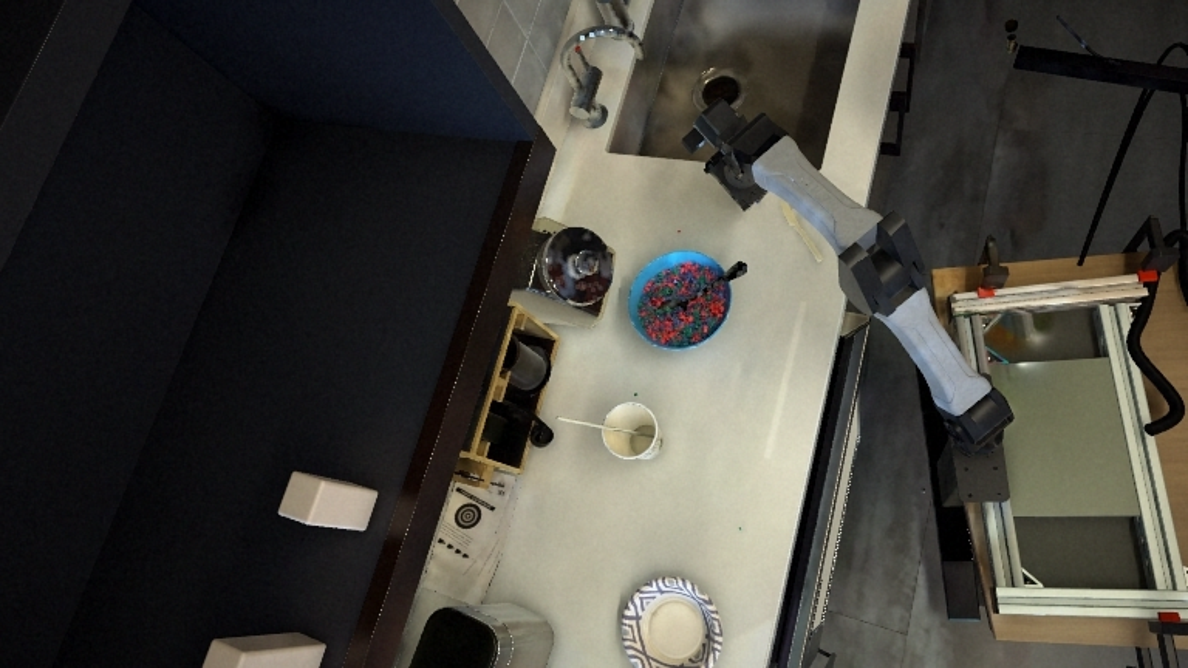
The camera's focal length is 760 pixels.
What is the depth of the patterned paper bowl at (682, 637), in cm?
115.2
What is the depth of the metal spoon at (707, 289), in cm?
133.2
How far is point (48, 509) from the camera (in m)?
0.699
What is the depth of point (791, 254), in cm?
128.6
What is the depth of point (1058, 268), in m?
1.270
